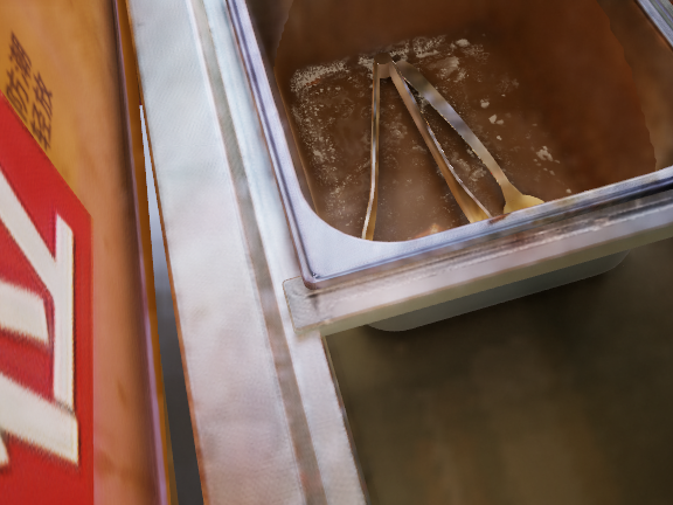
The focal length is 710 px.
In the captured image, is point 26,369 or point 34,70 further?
point 34,70

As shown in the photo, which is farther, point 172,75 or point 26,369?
point 172,75

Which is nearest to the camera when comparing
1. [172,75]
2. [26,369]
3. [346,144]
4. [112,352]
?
[26,369]

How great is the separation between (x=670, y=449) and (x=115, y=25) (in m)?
0.469

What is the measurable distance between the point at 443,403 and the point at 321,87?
309 millimetres

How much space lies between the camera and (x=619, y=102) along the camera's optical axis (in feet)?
1.620

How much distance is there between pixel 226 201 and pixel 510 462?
25.1cm

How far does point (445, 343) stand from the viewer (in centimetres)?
50.9

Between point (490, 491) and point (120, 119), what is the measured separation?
1.092ft

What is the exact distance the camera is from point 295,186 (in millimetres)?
398

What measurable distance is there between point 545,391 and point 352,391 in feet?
0.437

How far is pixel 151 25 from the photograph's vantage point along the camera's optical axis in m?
0.472

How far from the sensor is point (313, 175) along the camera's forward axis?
1.906ft

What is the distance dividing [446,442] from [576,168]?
0.244 m

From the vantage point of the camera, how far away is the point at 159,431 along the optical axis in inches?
14.61

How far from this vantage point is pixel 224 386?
0.334 meters

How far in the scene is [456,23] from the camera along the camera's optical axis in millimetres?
644

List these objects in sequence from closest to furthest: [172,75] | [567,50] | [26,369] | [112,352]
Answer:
[26,369]
[112,352]
[172,75]
[567,50]

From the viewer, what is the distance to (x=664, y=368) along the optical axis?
0.483 m

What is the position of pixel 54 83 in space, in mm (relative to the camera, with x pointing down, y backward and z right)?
(-81, -343, -136)

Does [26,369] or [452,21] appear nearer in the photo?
[26,369]

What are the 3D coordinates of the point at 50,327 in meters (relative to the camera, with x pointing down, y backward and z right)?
(0.029, -0.275, -0.110)

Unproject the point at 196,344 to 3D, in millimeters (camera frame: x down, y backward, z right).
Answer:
(45, -347, -68)
